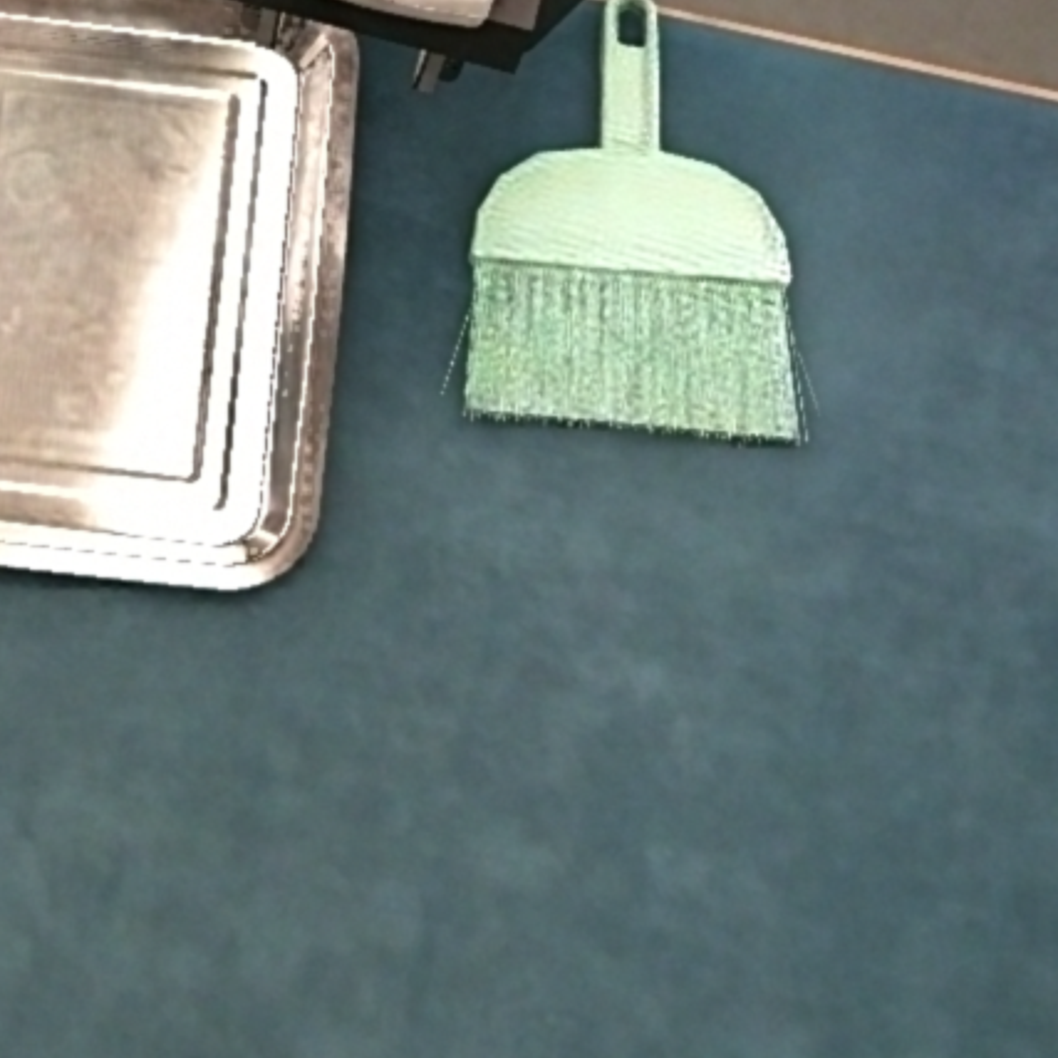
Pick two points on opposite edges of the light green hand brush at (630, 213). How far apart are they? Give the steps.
True size ≈ 10.8 cm
Endpoints: (478, 208), (772, 218)
Apparent size = √((772 − 478)² + (218 − 208)²) = 294 px
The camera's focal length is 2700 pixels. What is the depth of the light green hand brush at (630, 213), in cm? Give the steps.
Depth = focal length × true size ÷ apparent size = 2700 × 10.8 ÷ 294 = 99.2 cm
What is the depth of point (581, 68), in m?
1.02
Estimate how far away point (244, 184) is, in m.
0.98
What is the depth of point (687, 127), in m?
1.01
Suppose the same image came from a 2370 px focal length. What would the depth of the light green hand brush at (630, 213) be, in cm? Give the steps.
Depth = focal length × true size ÷ apparent size = 2370 × 10.8 ÷ 294 = 87.1 cm
